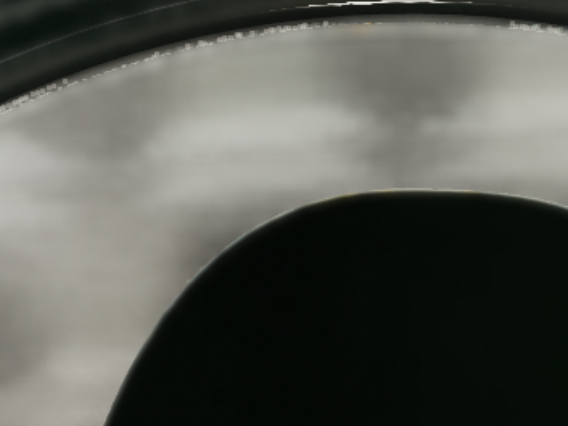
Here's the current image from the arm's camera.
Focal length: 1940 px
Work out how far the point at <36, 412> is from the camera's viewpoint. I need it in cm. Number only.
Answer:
20.3
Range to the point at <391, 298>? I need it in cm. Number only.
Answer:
15.9
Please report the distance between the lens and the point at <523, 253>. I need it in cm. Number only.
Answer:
16.1
